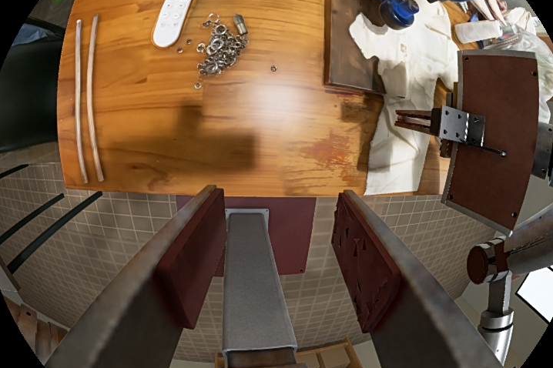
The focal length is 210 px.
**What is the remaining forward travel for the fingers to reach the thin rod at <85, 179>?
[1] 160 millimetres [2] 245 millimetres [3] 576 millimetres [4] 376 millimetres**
1

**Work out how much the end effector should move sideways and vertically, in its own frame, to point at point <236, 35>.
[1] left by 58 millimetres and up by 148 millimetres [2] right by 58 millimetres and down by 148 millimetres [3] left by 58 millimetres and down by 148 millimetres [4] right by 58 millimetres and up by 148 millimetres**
1

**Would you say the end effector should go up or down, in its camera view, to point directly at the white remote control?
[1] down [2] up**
2

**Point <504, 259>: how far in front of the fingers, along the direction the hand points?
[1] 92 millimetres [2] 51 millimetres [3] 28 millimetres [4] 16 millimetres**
2

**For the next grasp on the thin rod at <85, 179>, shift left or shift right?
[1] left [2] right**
1

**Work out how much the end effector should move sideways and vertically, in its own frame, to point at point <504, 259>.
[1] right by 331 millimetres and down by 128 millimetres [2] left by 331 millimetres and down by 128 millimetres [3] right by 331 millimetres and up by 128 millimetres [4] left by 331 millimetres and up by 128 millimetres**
1

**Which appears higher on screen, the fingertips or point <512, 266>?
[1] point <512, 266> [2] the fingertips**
2

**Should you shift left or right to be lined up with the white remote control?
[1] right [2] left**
2

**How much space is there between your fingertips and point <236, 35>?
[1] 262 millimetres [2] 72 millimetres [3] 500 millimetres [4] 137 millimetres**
1

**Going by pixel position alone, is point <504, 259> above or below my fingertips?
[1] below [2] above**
1

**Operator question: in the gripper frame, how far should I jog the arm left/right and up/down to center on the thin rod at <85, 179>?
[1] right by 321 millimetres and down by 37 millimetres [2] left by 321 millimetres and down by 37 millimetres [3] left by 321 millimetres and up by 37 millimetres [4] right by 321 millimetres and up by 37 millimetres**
2

